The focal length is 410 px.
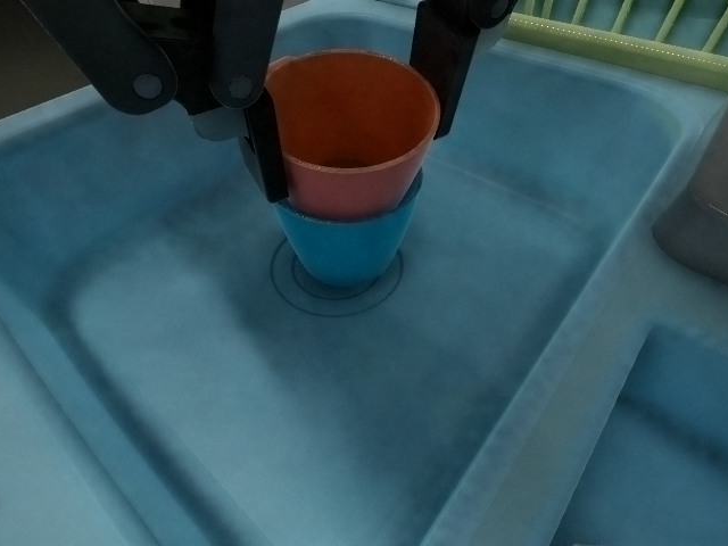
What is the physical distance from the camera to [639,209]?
111 millimetres

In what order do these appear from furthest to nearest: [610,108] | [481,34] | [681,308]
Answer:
1. [610,108]
2. [481,34]
3. [681,308]

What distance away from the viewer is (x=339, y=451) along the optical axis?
12.7 cm

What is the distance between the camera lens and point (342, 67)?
5.68 inches

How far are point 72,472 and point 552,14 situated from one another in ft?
1.14

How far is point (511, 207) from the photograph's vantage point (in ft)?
0.67

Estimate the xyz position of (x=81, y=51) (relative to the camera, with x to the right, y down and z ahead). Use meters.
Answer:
(-0.048, -0.037, 0.066)

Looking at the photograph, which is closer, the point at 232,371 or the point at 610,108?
the point at 232,371

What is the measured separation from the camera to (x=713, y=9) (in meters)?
0.24

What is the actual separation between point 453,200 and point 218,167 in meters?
0.12

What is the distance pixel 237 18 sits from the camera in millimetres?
75

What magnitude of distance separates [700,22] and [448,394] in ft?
0.88

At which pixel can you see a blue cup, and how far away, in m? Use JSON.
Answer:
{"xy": [348, 242], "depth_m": 0.140}

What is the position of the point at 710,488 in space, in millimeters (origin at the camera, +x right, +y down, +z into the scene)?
(74, 46, 91)

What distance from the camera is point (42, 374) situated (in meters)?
0.08

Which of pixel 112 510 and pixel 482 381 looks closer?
pixel 112 510

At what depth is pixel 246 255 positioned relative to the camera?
181 millimetres

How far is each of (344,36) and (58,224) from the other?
0.544 feet
